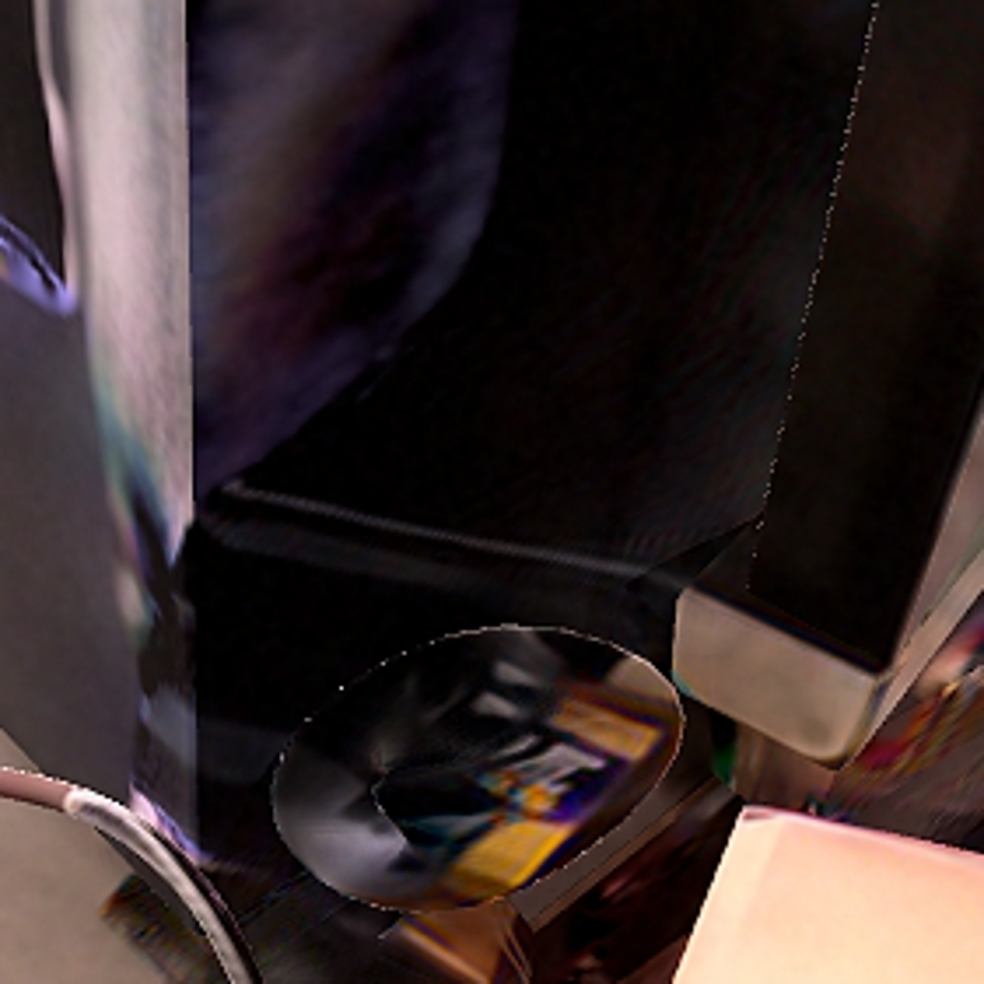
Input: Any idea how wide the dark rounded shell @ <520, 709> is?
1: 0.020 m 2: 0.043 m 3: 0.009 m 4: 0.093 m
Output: 4
